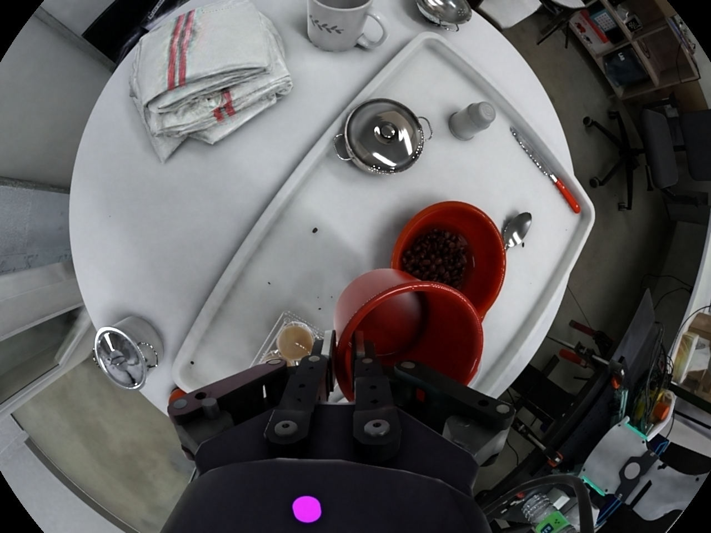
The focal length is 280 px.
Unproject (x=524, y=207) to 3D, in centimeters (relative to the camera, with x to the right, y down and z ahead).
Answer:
(27.3, -9.6, 39.3)

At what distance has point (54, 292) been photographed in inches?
14.07

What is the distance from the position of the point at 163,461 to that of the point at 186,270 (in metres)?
1.643

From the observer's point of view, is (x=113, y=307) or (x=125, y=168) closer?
(x=125, y=168)

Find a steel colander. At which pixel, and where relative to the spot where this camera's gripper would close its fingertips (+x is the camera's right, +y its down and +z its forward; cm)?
(445, 6), offset (16.1, -49.1, 14.7)

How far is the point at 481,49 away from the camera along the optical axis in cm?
35.0

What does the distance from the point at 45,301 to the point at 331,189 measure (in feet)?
2.170

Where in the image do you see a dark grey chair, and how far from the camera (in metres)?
(661, 172), 0.803 metres

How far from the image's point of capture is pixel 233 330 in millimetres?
355

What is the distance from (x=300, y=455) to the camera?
0.066 metres

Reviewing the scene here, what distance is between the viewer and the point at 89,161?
28.5cm

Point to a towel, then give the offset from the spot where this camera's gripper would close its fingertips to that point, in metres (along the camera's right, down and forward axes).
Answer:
(184, 69), offset (-0.187, -0.272, 0.052)

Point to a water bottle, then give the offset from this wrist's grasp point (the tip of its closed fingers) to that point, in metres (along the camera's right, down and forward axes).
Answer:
[537, 509], offset (0.401, 0.477, 0.182)

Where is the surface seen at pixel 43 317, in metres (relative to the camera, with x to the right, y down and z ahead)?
(-0.736, 0.120, 0.363)

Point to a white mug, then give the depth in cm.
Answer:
[330, 19], 24.6 cm

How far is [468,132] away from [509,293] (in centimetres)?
25.6

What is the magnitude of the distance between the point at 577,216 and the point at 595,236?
54.06 inches

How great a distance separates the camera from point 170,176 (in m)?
0.317

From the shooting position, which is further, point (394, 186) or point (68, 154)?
point (68, 154)

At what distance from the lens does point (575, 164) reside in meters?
1.206

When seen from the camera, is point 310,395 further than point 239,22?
No

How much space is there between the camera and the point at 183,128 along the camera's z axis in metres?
0.260
